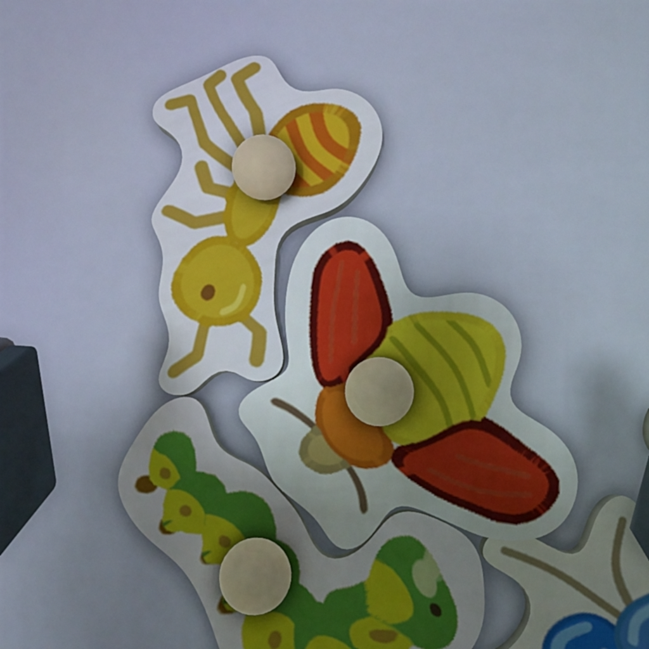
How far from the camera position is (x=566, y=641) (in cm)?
10.7

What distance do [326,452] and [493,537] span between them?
0.03 m

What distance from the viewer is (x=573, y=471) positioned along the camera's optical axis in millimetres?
113

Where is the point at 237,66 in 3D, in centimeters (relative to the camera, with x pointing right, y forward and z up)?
(-1.9, 13.0, 5.6)

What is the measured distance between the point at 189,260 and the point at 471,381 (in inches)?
2.41

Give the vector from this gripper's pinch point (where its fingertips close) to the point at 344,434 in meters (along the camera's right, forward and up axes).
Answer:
(0.002, 0.037, -0.006)

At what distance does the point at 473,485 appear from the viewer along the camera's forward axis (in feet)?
0.37

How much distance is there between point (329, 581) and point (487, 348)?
5.3cm

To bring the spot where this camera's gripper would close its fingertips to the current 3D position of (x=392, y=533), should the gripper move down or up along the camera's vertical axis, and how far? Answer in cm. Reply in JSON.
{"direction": "down", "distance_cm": 2.4}

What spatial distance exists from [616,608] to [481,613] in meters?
0.02

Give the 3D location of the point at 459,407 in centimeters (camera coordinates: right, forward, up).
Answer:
(2.6, 11.5, -1.6)

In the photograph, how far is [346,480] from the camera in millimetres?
114

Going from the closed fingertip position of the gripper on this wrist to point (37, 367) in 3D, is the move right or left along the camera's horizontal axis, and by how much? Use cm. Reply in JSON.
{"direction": "left", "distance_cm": 3.8}

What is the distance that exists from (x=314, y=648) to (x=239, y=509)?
2.8 cm

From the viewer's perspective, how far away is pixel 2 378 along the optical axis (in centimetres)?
7.0

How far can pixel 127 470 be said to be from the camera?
116mm

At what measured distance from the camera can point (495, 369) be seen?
11.6 centimetres

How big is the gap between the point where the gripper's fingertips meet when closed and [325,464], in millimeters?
38

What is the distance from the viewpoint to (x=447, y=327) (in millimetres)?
118

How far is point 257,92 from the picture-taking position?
129mm

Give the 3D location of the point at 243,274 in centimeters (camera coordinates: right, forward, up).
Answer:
(-1.6, 12.2, 1.0)

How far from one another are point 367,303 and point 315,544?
47 millimetres
